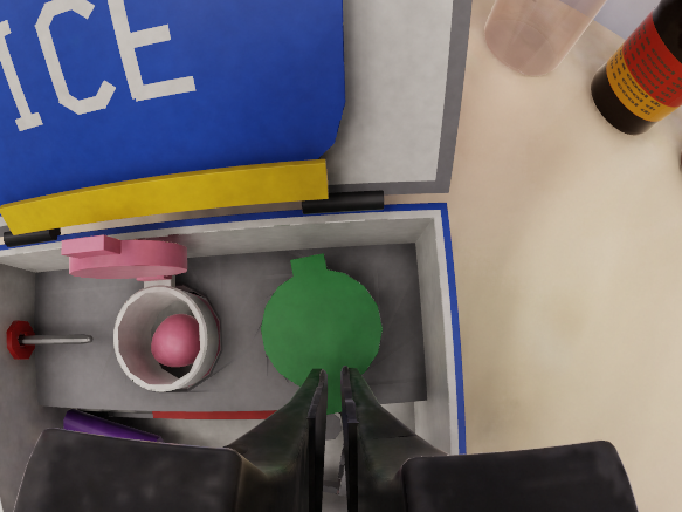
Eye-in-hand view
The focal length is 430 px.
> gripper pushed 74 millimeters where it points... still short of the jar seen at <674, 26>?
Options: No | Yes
Yes
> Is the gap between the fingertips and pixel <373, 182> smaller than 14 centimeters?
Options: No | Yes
Yes
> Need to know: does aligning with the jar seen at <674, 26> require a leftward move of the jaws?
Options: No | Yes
No
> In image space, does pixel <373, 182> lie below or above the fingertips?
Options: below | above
above
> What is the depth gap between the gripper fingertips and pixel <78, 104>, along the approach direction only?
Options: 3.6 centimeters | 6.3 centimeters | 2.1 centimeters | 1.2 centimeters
3.6 centimeters
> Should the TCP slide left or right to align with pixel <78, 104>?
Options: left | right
left
